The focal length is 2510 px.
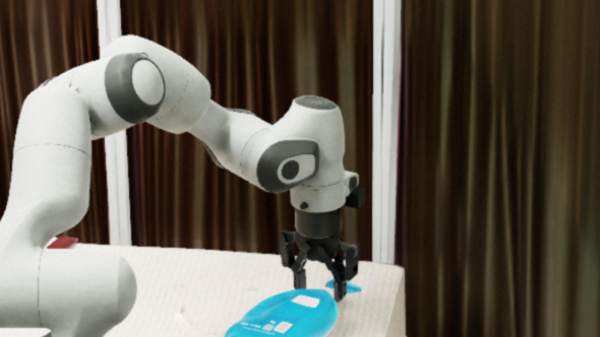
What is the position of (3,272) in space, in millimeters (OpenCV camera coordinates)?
(-405, 142, 3424)

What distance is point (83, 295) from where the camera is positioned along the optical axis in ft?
11.20

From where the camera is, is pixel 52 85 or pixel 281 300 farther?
pixel 281 300

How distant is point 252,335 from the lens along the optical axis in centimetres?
390.5

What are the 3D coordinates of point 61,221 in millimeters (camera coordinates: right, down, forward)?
(-332, 74, 3491)

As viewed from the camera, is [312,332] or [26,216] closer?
[26,216]

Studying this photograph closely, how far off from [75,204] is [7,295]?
0.543 ft

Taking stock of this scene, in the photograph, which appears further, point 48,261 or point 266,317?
point 266,317

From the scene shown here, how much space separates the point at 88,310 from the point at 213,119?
603 mm

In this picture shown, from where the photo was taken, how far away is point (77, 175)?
3.50m

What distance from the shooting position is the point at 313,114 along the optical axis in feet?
12.86

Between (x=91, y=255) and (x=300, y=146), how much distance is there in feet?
1.86

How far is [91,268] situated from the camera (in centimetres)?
342.3

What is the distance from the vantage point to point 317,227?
13.133 feet

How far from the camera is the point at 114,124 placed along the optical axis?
3601 millimetres

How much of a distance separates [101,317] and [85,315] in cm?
2.2

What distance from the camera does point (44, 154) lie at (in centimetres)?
348.9
